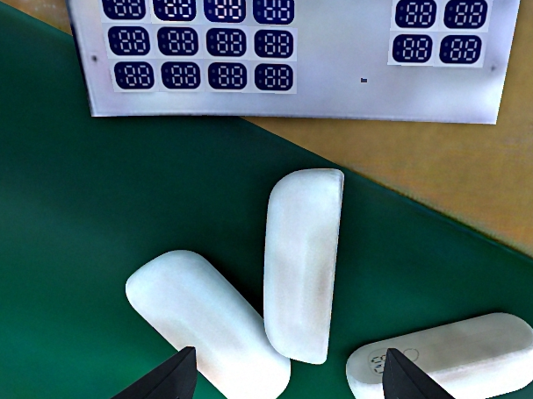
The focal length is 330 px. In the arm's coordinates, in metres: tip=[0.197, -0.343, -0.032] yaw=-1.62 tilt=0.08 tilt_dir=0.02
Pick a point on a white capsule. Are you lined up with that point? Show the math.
White capsule: pixel (298, 240)
Spot straight below the gripper: (297, 282)
Gap right in the picture ≈ 0.000 m
Gap up in the picture ≈ 0.021 m
Picture right, in the arm's axes = (cos(yaw), sin(yaw)) = (cos(-1.62), sin(-1.62)) = (-0.049, -0.999)
Picture up, in the arm's axes = (-sin(yaw), cos(yaw)) = (0.999, -0.049)
Move = gap right × picture right + gap up × picture up = 0.000 × (-0.049, -0.999) + 0.021 × (0.999, -0.049) = (0.021, -0.001) m
New position = tip + move = (0.197, -0.343) + (0.021, -0.001) = (0.218, -0.344) m
Distance to move = √(0.021² + (-0.001)²) = 0.021 m
Lined up (within 0.02 m)? 0.021 ≥ 0.02, so no
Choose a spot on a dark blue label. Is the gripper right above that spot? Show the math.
Dark blue label: pixel (283, 13)
Spot straight below the gripper: (297, 282)
Gap right in the picture ≈ -0.013 m
Gap up in the picture ≈ 0.125 m
Picture right, in the arm's axes = (cos(yaw), sin(yaw)) = (cos(-1.62), sin(-1.62)) = (-0.049, -0.999)
Picture up, in the arm's axes = (-sin(yaw), cos(yaw)) = (0.999, -0.049)
Move = gap right × picture right + gap up × picture up = -0.013 × (-0.049, -0.999) + 0.125 × (0.999, -0.049) = (0.126, 0.007) m
New position = tip + move = (0.197, -0.343) + (0.126, 0.007) = (0.323, -0.336) m
Distance to move = √(0.126² + 0.007²) = 0.126 m
Lined up (within 0.02 m)? 0.126 ≥ 0.02, so no
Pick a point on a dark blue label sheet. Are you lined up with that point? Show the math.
Dark blue label sheet: pixel (392, 52)
Spot straight below the gripper: (297, 282)
Gap right in the picture ≈ 0.041 m
Gap up in the picture ≈ 0.111 m
Picture right, in the arm's axes = (cos(yaw), sin(yaw)) = (cos(-1.62), sin(-1.62)) = (-0.049, -0.999)
Picture up, in the arm's axes = (-sin(yaw), cos(yaw)) = (0.999, -0.049)
Move = gap right × picture right + gap up × picture up = 0.041 × (-0.049, -0.999) + 0.111 × (0.999, -0.049) = (0.109, -0.046) m
New position = tip + move = (0.197, -0.343) + (0.109, -0.046) = (0.306, -0.389) m
Distance to move = √(0.109² + (-0.046)²) = 0.118 m
Lined up (within 0.02 m)? 0.118 ≥ 0.02, so no
